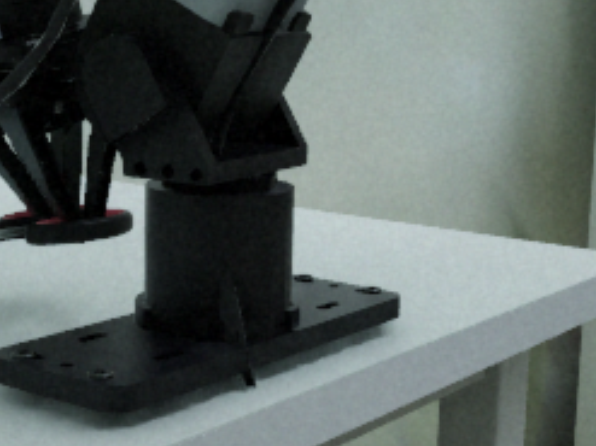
Tell me the distance from the camera to the red handled scissors near (30, 232). (in centimeters) Answer: ~61 centimeters
Which of the two, the spot at (558, 112) or the spot at (283, 198), is further from the camera? Answer: The spot at (558, 112)
The spot at (524, 87) or the spot at (49, 418): which one is nearer the camera? Answer: The spot at (49, 418)
What is the direct line distance between the red handled scissors near (30, 232) and the spot at (49, 418) in centimeters? Answer: ~15 centimeters
So how far away from us is the spot at (507, 153) in this picture in centimeters? Answer: ~189 centimeters
